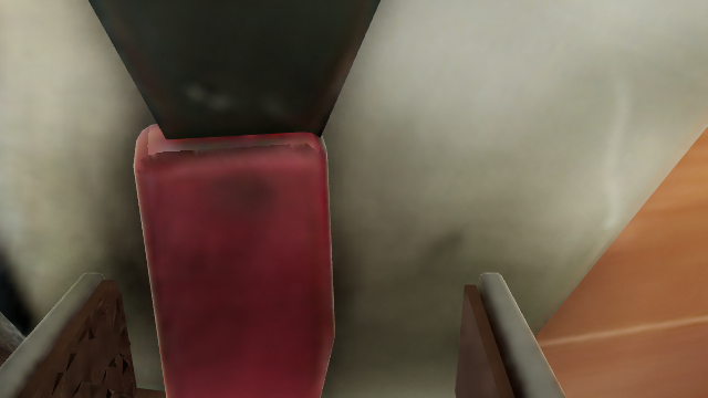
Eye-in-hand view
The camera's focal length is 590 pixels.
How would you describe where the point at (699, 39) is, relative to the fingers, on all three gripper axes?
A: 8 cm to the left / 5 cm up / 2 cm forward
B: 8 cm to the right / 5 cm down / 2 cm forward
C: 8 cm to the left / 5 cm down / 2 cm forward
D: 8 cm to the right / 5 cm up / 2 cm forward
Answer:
D: 8 cm to the right / 5 cm up / 2 cm forward
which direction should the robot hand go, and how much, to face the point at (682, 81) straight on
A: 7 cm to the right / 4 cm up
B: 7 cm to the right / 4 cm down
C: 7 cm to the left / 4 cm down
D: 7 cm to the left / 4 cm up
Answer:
A: 7 cm to the right / 4 cm up
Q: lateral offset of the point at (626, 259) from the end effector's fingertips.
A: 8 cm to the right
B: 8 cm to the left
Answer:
A: 8 cm to the right
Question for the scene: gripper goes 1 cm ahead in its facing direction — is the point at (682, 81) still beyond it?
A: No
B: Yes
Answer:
B: Yes
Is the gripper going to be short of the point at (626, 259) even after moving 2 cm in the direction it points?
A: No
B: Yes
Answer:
B: Yes
